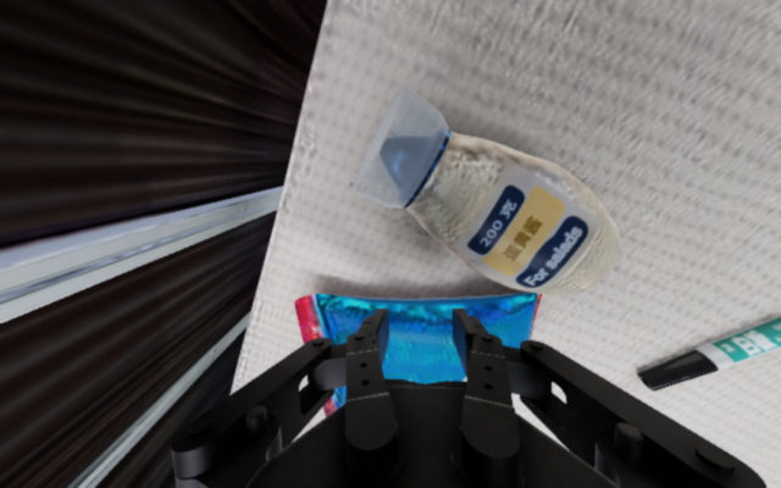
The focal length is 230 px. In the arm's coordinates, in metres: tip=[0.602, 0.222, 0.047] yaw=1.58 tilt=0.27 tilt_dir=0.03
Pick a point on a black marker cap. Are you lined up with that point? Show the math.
Black marker cap: pixel (683, 362)
Where the gripper would land: (418, 288)
Offset right in the image ≈ 0.206 m
Offset up in the image ≈ -0.063 m
Image right, in the arm's axes = (cos(yaw), sin(yaw)) = (cos(1.58), sin(1.58)) = (-0.009, 1.000)
Image up, in the arm's axes = (-sin(yaw), cos(yaw)) = (-1.000, -0.009)
Move = offset right × image right + offset up × image up = 0.206 × (-0.009, 1.000) + (-0.063) × (-1.000, -0.009) = (0.061, 0.207) m
Target = tip + move = (0.602, 0.222) + (0.061, 0.207) = (0.663, 0.429) m
Length of the move = √(0.061² + 0.207²) = 0.216 m
Lined up (within 0.02 m)? 0.216 ≥ 0.02, so no
